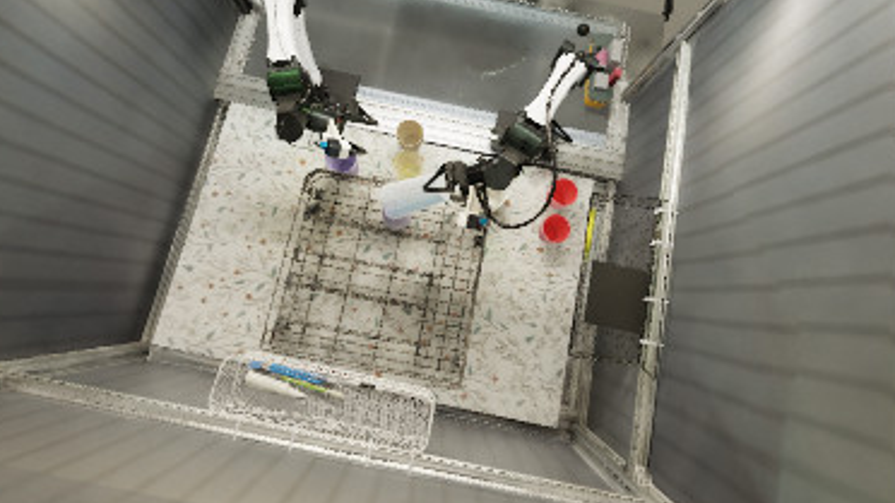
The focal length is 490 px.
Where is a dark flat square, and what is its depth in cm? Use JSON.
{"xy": [619, 309], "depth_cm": 112.0}
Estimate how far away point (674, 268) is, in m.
1.04
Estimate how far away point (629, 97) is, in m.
1.52
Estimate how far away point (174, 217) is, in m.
1.38
